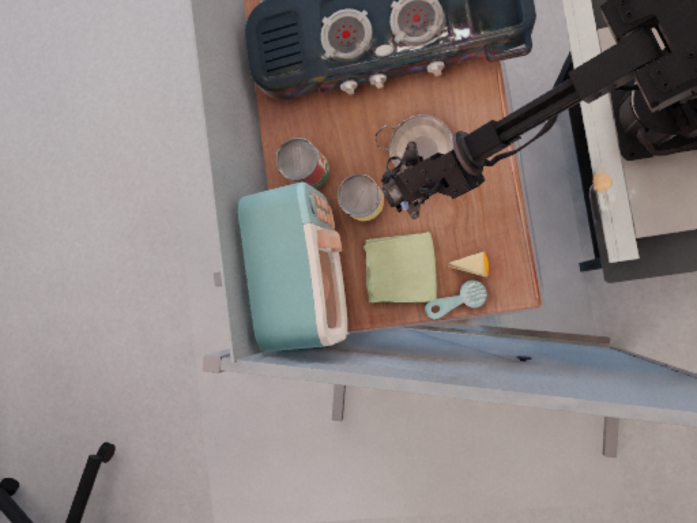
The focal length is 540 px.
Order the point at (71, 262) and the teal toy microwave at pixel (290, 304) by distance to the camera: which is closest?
The teal toy microwave at pixel (290, 304).
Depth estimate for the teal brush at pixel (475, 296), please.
Approx. 80.9 cm.
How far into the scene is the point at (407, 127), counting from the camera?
Approx. 85.4 cm.
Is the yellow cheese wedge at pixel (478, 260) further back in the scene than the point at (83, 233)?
No.
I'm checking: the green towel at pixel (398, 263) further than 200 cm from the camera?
No.
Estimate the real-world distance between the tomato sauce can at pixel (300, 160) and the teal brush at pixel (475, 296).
Approx. 33.4 cm.
